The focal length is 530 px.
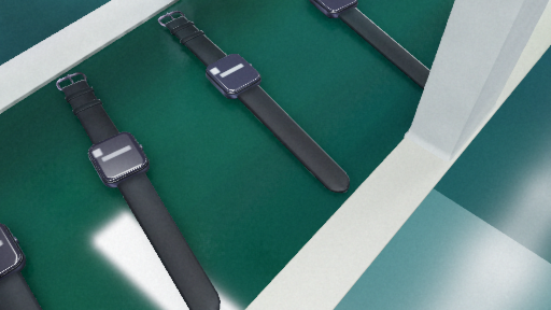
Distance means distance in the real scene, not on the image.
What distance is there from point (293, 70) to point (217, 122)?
3.42 inches

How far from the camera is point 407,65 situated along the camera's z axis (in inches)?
18.53

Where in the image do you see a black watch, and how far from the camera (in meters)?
(234,74), 0.450 meters

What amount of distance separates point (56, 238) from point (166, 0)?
0.857 feet

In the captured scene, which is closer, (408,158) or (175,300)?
(175,300)

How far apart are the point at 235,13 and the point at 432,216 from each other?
27.2 cm

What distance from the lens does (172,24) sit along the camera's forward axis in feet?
1.633

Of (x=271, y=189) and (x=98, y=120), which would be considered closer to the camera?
(x=271, y=189)

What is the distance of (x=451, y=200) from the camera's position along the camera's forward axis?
39.1 centimetres

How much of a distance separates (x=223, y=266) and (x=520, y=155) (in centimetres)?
24.5

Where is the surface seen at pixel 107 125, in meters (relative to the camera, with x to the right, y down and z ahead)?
(-0.133, -0.023, 0.422)

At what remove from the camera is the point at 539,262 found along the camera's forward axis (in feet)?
1.190

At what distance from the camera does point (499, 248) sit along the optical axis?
0.368m

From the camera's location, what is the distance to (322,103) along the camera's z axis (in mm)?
449

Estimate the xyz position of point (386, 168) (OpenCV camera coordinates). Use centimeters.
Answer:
(8.5, 1.0, 40.6)

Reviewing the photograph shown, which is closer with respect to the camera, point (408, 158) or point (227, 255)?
point (227, 255)

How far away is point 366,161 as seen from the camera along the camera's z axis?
413 mm

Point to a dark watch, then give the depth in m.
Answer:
(383,45), 0.484 m

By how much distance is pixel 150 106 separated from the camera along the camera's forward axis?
44.4 cm
